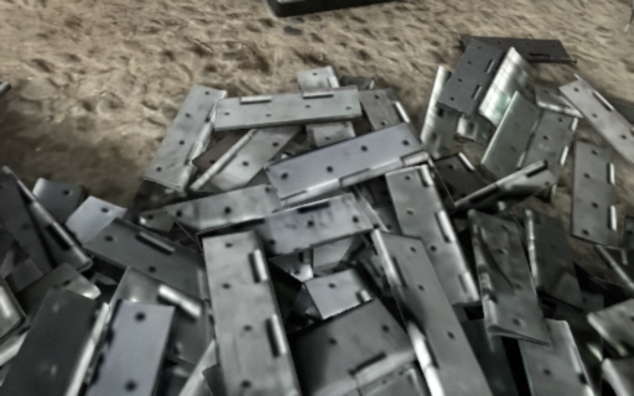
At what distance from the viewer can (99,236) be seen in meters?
0.318

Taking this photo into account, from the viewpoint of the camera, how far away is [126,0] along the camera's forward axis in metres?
0.547

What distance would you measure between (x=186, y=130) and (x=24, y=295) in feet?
0.630

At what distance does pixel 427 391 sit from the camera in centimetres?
26.3

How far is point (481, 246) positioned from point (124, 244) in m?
0.238

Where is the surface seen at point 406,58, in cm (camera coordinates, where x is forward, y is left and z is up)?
(54.3, -9.7, 15.1)

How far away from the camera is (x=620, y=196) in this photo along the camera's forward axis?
45.7 cm

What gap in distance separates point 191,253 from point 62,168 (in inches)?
5.97

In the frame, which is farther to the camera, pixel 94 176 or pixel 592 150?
pixel 592 150

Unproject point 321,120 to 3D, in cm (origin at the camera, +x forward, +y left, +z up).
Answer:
(41.6, -0.4, 6.4)

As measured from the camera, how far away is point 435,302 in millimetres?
299

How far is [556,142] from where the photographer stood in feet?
1.578

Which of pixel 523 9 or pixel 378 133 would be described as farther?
pixel 523 9

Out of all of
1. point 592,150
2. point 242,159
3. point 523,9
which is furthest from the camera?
point 523,9

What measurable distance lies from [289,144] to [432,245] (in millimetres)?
155

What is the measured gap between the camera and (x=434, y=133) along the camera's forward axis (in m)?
0.470

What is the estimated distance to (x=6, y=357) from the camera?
25.1 centimetres
